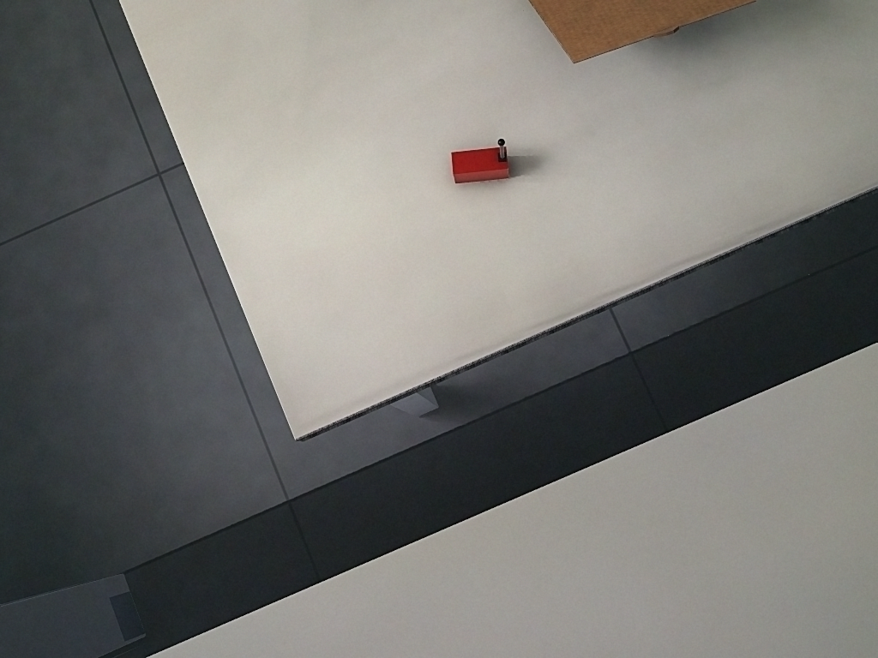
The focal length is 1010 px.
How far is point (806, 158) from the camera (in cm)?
88.6
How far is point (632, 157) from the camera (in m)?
0.90
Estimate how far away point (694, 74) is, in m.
0.91
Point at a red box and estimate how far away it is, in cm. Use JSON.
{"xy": [475, 165], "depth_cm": 87.9}
